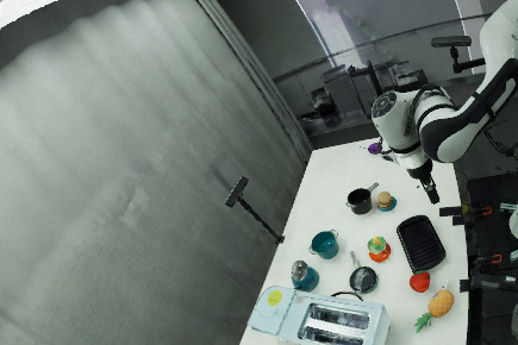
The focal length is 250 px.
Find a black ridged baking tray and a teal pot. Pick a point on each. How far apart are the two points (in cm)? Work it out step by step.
Black ridged baking tray: at (426, 250), depth ≈ 83.1 cm
Teal pot: at (328, 239), depth ≈ 112.4 cm
Difference in the image plane ≈ 35.4 cm
Depth difference = 112.4 - 83.1 = 29.3 cm
Distance = sqrt(difference in the image plane^2 + depth difference^2) = sqrt(35.4^2 + 29.3^2) = 46.0 cm
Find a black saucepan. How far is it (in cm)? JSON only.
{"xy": [355, 201], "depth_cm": 119.0}
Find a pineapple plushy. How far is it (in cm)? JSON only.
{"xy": [443, 303], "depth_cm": 60.6}
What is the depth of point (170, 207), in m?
1.276
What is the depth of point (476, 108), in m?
0.292
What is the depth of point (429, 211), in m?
0.938
